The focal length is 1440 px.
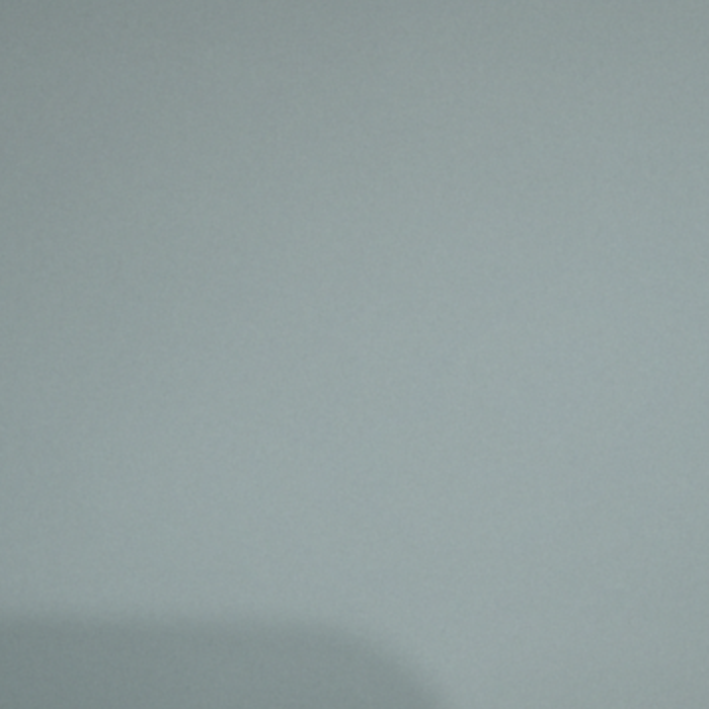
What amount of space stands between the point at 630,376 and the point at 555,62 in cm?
4.5

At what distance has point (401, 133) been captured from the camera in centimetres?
17.5

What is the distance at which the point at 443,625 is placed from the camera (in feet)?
0.476

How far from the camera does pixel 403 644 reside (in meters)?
0.144

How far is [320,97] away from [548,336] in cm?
4.3

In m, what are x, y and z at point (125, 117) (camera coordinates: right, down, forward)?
(-0.028, -0.029, 0.177)

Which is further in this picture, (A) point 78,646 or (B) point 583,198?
(B) point 583,198

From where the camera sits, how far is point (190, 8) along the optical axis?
18.5cm

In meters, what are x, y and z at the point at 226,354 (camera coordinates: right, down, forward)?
(-0.014, 0.000, 0.161)

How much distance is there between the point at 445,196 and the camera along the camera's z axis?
17.0 cm

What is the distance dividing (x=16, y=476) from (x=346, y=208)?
0.049 meters

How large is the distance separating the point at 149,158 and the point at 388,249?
0.031 m

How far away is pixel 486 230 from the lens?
0.551 ft

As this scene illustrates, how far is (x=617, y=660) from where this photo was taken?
0.143m

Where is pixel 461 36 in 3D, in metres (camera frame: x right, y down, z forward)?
(0.013, -0.040, 0.182)

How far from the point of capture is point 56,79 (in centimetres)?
18.0

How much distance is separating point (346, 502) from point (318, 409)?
0.038 feet

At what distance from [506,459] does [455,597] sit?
0.65 inches

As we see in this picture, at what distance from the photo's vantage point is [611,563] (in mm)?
148
